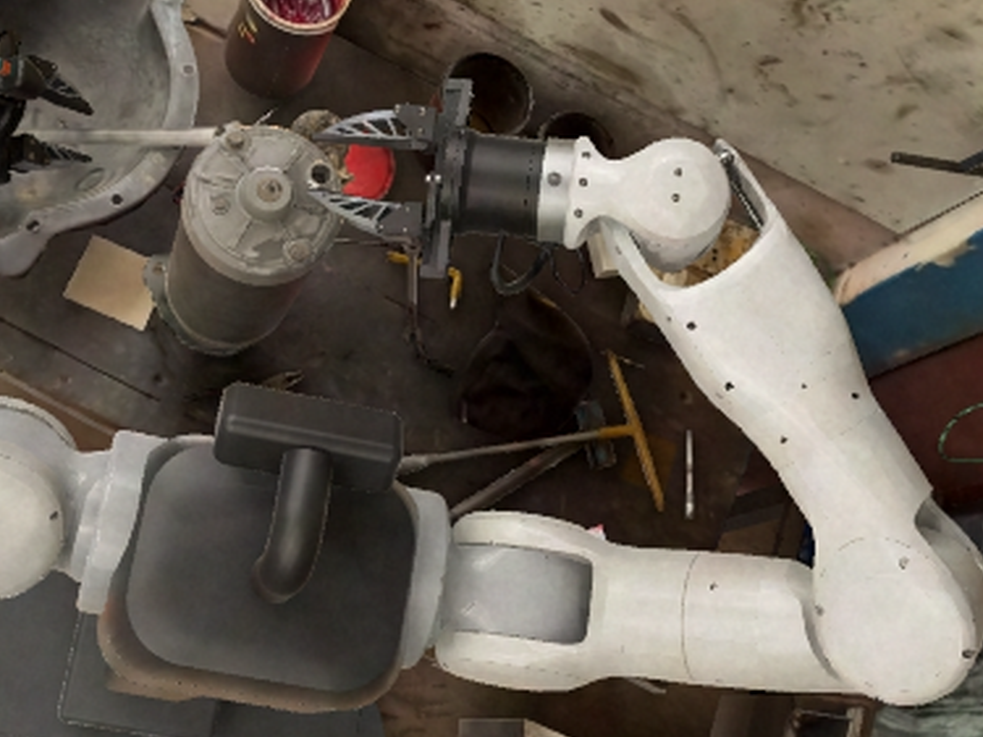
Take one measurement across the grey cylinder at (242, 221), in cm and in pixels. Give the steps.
Physical span: about 12.7 cm
Opposite edges: (183, 192), (319, 260)
Span in pixels = sqrt((319 - 183)^2 + (260 - 192)^2) = 152 px
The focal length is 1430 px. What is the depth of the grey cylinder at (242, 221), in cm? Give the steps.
Distance = focal length * physical span / span in pixels = 1430 * 12.7 / 152 = 119.5 cm
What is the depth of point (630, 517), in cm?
161.1
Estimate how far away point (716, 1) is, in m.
1.347
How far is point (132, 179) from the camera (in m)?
1.400
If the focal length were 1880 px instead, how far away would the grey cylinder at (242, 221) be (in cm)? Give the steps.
Distance = focal length * physical span / span in pixels = 1880 * 12.7 / 152 = 157.1 cm
